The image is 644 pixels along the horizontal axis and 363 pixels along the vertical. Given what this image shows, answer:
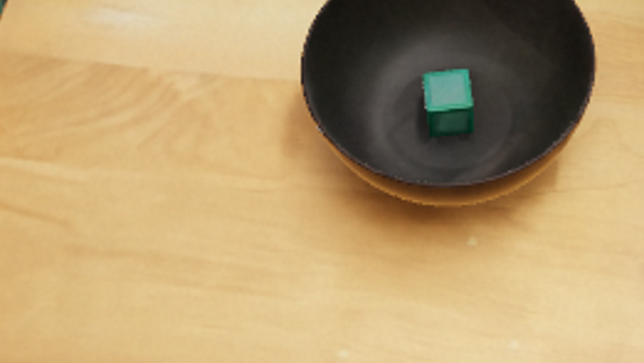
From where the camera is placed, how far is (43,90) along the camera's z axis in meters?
0.910

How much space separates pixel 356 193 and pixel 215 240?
0.088 meters

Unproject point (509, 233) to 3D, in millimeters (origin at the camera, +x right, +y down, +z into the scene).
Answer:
(110, 31, 818)

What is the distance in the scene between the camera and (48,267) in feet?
2.766

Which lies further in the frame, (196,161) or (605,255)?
(196,161)

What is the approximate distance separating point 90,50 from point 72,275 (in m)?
0.163

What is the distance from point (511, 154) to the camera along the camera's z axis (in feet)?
2.740

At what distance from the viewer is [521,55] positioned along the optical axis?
0.864m

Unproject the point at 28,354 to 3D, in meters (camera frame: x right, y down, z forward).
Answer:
(-0.166, 0.098, 0.816)

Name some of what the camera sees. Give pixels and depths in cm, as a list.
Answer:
- black bowl (509, 35): 86.8 cm
- green block (455, 92): 82.9 cm

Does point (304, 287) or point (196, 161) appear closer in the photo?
point (304, 287)

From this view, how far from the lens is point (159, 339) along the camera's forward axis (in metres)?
0.810

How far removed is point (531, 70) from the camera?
859 mm

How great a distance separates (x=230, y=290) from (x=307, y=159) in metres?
0.097

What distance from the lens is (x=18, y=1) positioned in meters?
0.951

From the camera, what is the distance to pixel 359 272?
0.817 metres

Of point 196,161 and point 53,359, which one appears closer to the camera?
point 53,359

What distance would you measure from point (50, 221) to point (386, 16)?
239 millimetres
